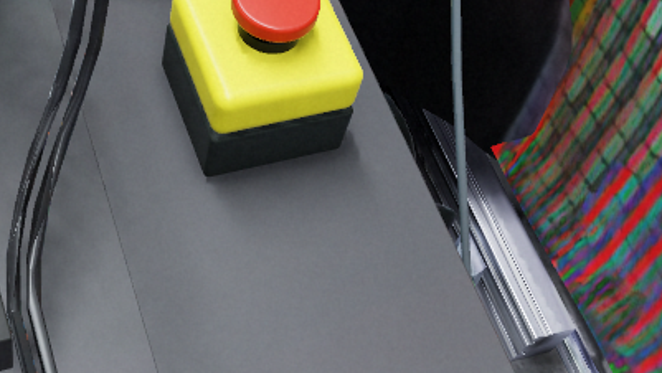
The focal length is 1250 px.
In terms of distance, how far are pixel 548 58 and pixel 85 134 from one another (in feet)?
2.733

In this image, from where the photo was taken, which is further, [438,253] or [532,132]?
[532,132]

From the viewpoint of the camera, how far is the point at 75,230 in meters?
0.550

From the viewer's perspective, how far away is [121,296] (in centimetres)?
53.7

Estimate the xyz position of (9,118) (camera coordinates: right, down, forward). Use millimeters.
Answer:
(-150, -32, 573)

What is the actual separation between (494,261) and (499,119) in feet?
0.624

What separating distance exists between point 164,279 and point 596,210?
86.0 cm

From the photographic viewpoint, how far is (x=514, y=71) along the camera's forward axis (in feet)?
4.497

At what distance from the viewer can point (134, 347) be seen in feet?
1.726

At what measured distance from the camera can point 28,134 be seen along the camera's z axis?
1.873 feet

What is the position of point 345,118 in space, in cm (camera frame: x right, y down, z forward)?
(0.7, -3.2, 59.0)

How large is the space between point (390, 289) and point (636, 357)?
82.3cm

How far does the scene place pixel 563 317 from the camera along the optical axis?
150.0cm

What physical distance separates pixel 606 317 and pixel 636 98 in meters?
0.260

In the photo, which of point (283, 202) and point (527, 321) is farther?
point (527, 321)

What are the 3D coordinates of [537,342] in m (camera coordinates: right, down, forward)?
(0.244, 0.184, 1.495)

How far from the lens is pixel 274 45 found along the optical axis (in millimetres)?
555

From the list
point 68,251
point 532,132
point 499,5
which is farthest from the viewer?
point 532,132

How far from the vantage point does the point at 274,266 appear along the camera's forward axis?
1.887 feet

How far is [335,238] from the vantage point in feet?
1.934

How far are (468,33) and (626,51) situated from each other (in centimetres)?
20.0

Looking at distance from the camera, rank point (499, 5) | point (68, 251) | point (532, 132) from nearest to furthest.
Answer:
point (68, 251)
point (499, 5)
point (532, 132)

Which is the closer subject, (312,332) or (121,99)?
(312,332)
